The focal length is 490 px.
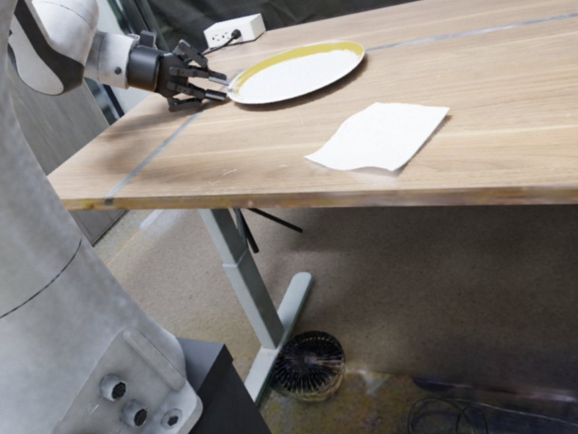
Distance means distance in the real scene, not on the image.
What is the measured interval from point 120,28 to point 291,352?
1.77m

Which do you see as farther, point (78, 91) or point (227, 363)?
point (78, 91)

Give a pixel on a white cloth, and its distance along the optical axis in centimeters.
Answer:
(359, 139), 65.4 centimeters

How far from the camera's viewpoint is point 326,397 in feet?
4.44

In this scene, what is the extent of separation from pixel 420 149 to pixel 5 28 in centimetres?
45.9

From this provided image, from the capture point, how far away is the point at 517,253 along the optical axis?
1601 mm

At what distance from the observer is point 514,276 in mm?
1527

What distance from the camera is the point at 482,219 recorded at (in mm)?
1780

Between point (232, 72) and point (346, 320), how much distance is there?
87.4 centimetres

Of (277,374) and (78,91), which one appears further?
(78,91)

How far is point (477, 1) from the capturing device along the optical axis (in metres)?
0.98

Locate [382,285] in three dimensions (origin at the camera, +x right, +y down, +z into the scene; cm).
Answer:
(31.7, 23.2, 166.2)

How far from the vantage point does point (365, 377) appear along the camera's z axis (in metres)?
1.39

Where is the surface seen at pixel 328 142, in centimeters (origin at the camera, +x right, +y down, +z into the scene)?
(5.3, -10.1, 67.0)

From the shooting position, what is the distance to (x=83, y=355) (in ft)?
1.03

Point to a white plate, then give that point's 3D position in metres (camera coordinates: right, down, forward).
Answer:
(286, 70), at (-0.006, -0.289, 0.981)

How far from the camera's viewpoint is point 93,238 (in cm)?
247.8

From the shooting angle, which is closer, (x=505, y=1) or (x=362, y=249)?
(x=505, y=1)

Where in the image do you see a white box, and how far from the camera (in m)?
[218, 31], 1.260 m

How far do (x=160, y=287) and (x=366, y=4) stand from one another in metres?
1.36
